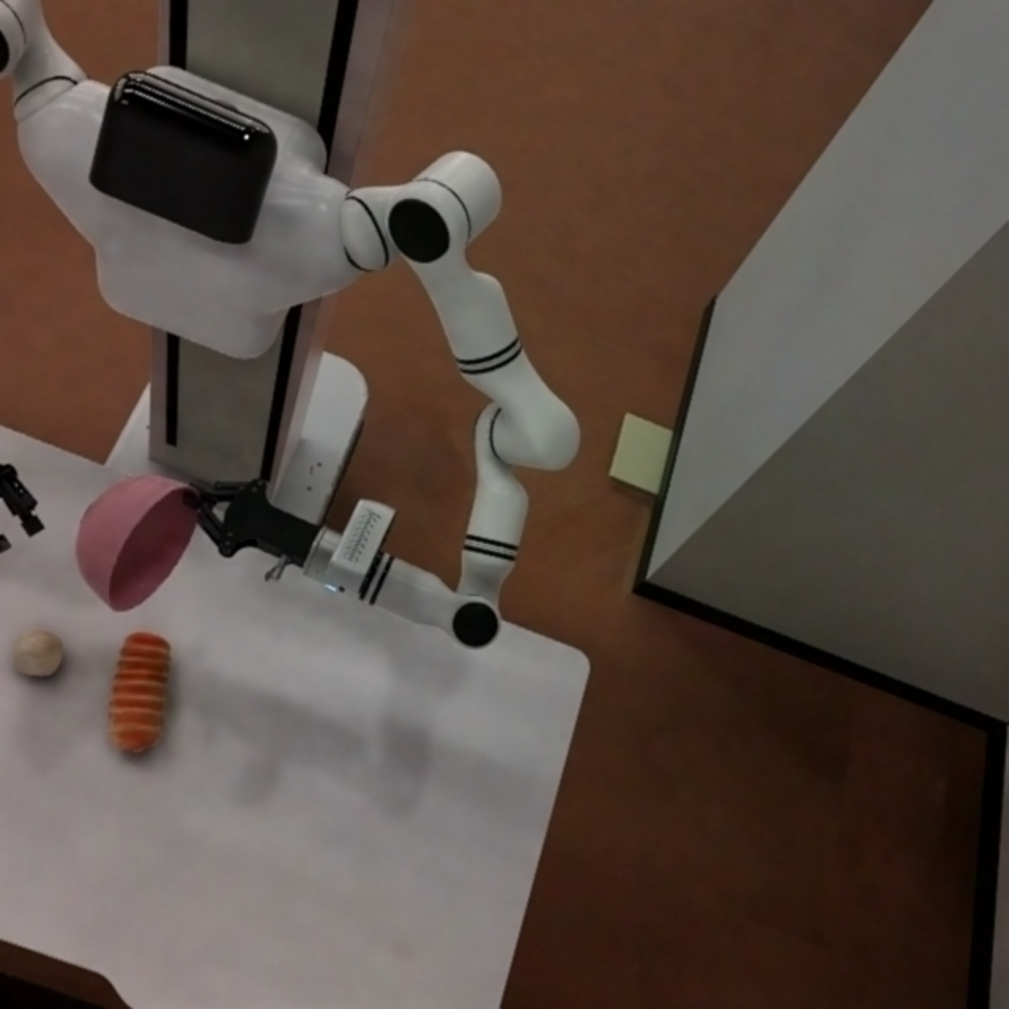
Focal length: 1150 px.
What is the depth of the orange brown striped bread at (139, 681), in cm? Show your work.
True size ≈ 14.4 cm
Edge pixels: (132, 750), (145, 632)
Apparent size = √((145 − 132)² + (750 − 632)²) = 119 px
Depth = focal length × true size ÷ apparent size = 1150 × 14.4 ÷ 119 = 139.2 cm
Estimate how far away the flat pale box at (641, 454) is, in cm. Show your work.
True size ≈ 12.2 cm
Edge pixels: (616, 448), (666, 461)
Apparent size = √((666 − 616)² + (461 − 448)²) = 52 px
Depth = focal length × true size ÷ apparent size = 1150 × 12.2 ÷ 52 = 269.8 cm
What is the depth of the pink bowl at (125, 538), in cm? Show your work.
True size ≈ 13.8 cm
Edge pixels: (86, 583), (186, 484)
Apparent size = √((186 − 86)² + (583 − 484)²) = 141 px
Depth = focal length × true size ÷ apparent size = 1150 × 13.8 ÷ 141 = 112.6 cm
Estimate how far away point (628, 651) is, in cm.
244.1
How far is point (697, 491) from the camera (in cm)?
232.6
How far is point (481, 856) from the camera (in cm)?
143.5
